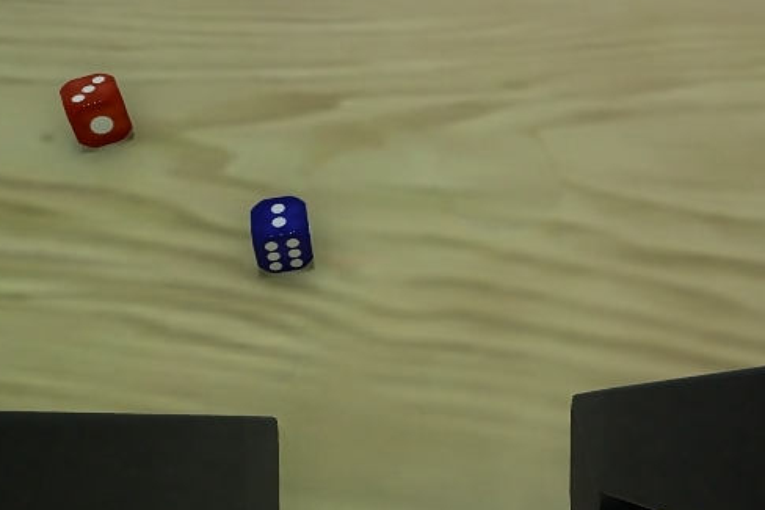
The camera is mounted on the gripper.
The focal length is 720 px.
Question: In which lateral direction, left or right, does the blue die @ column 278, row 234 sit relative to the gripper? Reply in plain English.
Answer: Horizontally, the blue die @ column 278, row 234 is offset from the gripper to the left.

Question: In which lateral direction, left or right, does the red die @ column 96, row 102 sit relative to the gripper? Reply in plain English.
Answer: Horizontally, the red die @ column 96, row 102 is offset from the gripper to the left.

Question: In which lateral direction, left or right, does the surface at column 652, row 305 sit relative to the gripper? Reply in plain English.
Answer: Horizontally, the surface at column 652, row 305 is offset from the gripper to the right.

